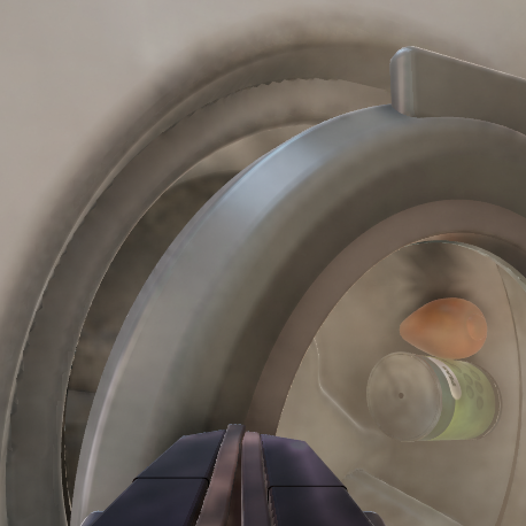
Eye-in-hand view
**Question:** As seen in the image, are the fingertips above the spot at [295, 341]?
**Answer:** No.

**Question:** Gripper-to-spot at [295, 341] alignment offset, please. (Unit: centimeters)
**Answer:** Right 1.3 centimeters and up 2.4 centimeters.

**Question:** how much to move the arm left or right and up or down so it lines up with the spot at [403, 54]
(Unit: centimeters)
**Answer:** Right 4.4 centimeters and up 10.1 centimeters.

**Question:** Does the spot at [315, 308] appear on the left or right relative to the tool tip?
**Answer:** Right.

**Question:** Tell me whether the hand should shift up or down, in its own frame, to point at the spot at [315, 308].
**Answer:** Up.

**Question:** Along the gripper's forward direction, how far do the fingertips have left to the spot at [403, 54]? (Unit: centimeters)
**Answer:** 3.7 centimeters.

